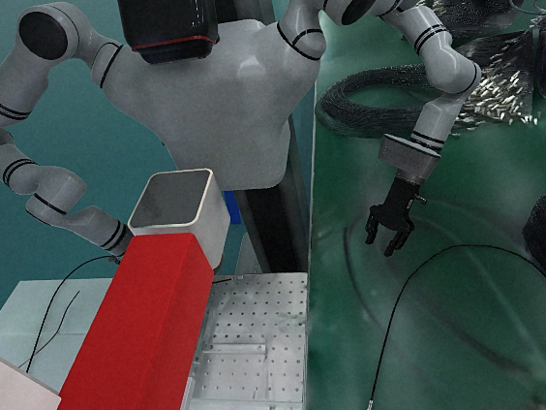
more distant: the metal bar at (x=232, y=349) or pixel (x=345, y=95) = pixel (x=345, y=95)
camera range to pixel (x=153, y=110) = 0.615 m
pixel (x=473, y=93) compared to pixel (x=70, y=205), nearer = pixel (x=70, y=205)
